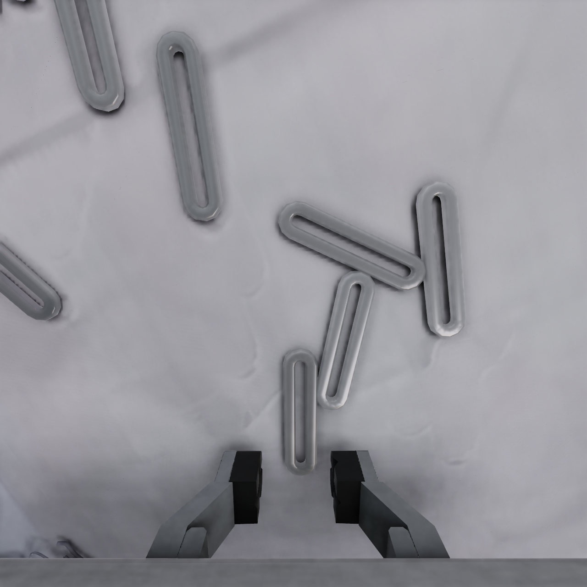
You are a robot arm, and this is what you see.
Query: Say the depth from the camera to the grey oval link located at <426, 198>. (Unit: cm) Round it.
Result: 11 centimeters.
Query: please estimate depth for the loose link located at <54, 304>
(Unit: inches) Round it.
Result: 5 inches.
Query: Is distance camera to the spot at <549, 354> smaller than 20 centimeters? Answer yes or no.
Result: Yes.
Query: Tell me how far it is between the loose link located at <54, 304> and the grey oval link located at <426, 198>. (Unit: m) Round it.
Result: 0.15 meters.
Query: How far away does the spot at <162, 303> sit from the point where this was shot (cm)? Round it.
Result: 12 centimeters.
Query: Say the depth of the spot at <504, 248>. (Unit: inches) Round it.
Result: 4 inches.
